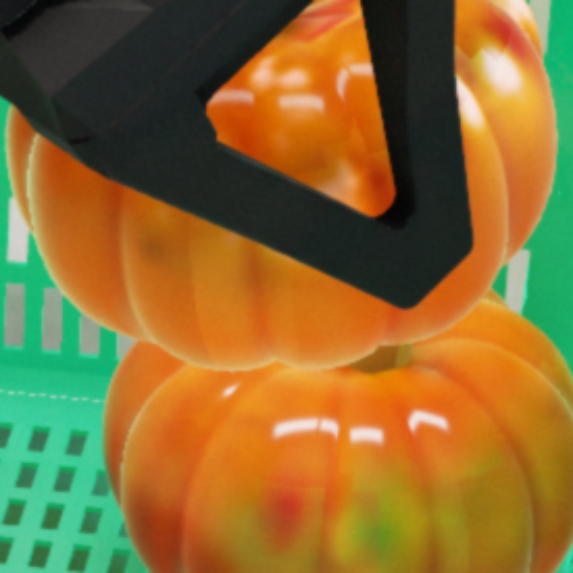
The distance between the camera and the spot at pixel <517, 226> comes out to 28 inches.
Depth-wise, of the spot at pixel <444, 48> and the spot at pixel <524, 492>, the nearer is the spot at pixel <444, 48>.
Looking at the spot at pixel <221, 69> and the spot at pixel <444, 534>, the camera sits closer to the spot at pixel <221, 69>.
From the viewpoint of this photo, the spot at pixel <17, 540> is 35 inches away.
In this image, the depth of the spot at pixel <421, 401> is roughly 33 inches.
